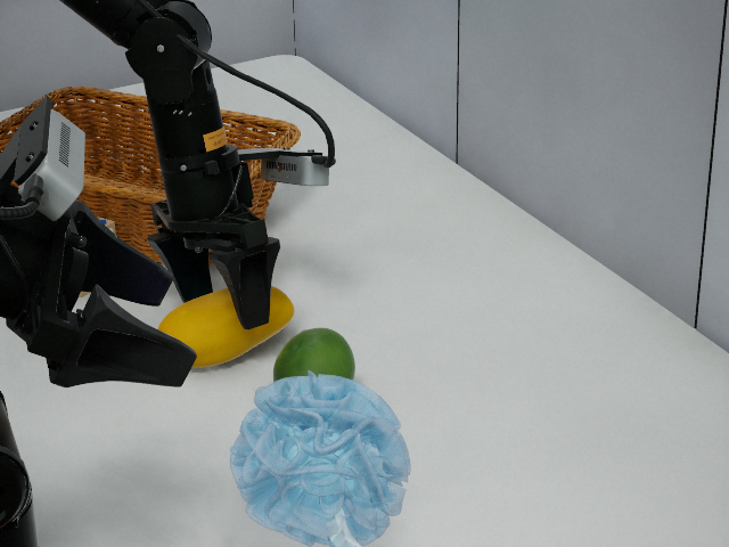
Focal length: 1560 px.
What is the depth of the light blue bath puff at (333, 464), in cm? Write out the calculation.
True size ~ 12.4 cm
Edge pixels: (241, 424), (404, 495)
Size in the image = sqrt((404 - 241)**2 + (495 - 424)**2) = 178 px
Depth = focal length * true size / size in the image = 1560 * 12.4 / 178 = 108.7 cm
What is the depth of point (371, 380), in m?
1.297
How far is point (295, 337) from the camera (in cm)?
124.2
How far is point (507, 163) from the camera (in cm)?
158.2
